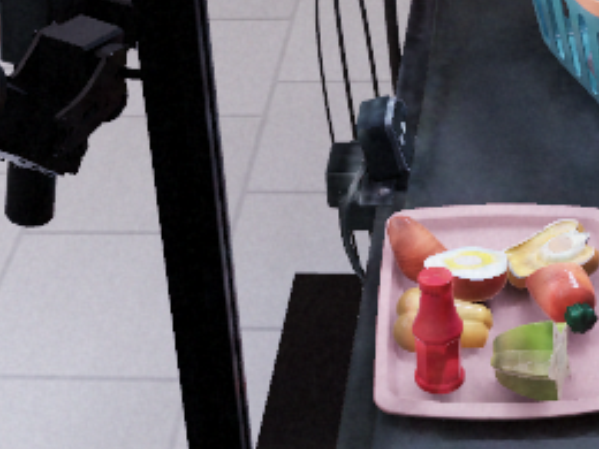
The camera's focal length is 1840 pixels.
What's the distance from my viewpoint to the surface at (26,284) in metres? No need to be exact.
The surface at (26,284) is at a depth of 2.6m.

Can you tell me which is farther away, the ketchup at (434,341) or the surface at (291,178)?
For the ketchup at (434,341) versus the surface at (291,178), the deeper object is the surface at (291,178).

camera distance: the surface at (252,390) less than the surface at (180,95)?
No

The surface at (466,378) closer than 1.9m to the lens?
Yes

Need depth of the surface at (97,291) from the camera. (in metres) No need to be exact.
From the lens, the surface at (97,291) is about 2.6m away.

How far away does the surface at (335,422) sit from the point where this was shot in metres? No need to be exact.
The surface at (335,422) appears at a camera distance of 2.2m.

Tell me how far it is between the surface at (291,178) and the ketchup at (434,341). (in metres) No need to be exact.
Measured point to point, the surface at (291,178) and the ketchup at (434,341) are 1.7m apart.

